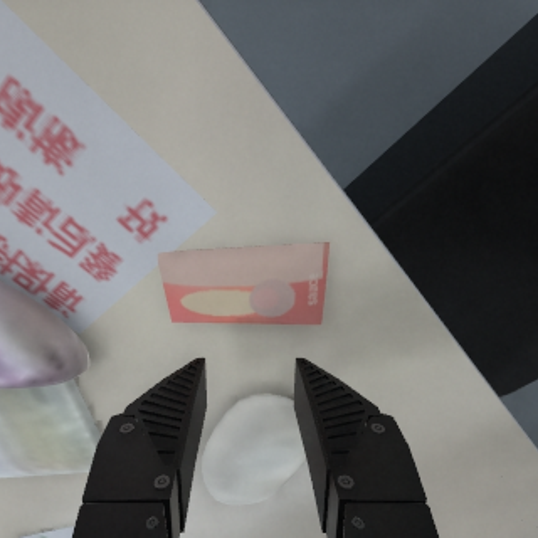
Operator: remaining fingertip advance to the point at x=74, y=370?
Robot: 0.2 in
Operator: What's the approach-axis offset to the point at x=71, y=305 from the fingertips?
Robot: 0.6 in
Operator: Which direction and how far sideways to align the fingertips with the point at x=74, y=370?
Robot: 3.5 in left
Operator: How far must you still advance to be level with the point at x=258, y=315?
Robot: 0.3 in
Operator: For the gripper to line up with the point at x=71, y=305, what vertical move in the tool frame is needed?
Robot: 1.4 in up
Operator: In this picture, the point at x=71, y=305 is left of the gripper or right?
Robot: left
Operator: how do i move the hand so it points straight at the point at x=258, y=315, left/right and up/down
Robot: 0.1 in right; 1.2 in up
